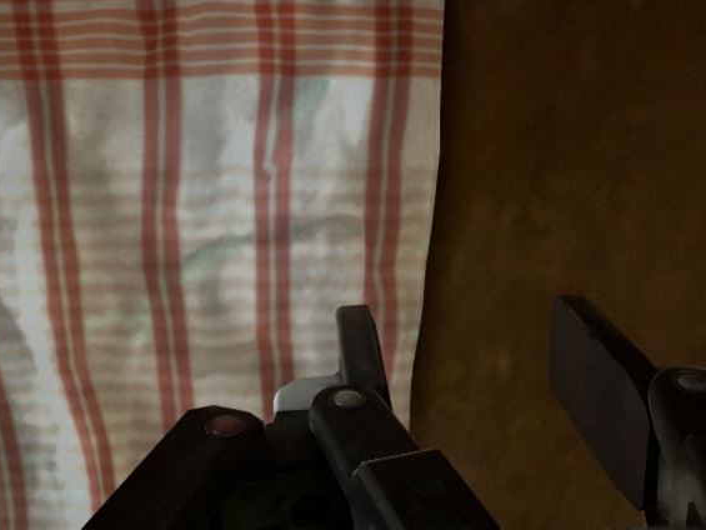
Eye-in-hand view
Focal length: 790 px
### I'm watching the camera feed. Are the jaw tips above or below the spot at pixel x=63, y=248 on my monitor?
below

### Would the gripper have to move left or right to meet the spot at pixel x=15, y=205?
left

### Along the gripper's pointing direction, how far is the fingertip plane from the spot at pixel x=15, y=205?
around 4 cm

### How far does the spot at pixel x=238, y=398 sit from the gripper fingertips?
around 8 cm

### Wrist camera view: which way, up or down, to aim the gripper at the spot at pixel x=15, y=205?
up

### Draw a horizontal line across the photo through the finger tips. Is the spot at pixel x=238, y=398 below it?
yes

